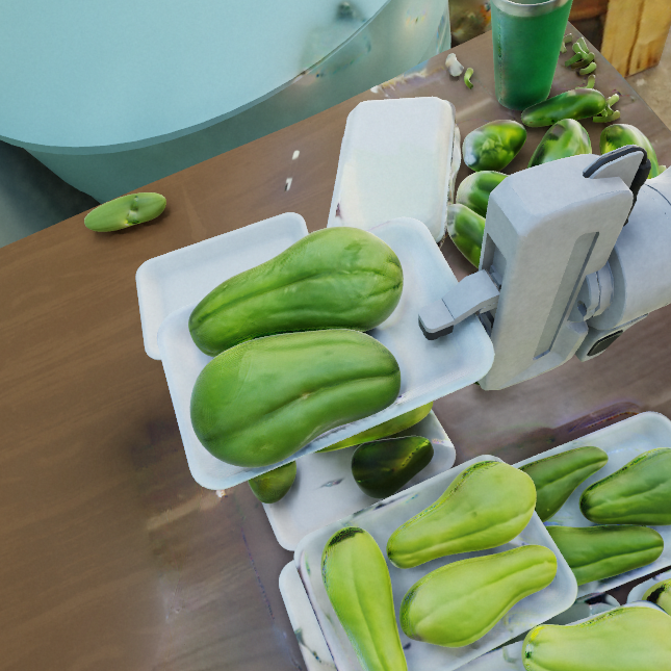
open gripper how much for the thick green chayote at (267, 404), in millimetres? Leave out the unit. 68
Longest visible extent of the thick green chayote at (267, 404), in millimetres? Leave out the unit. 122
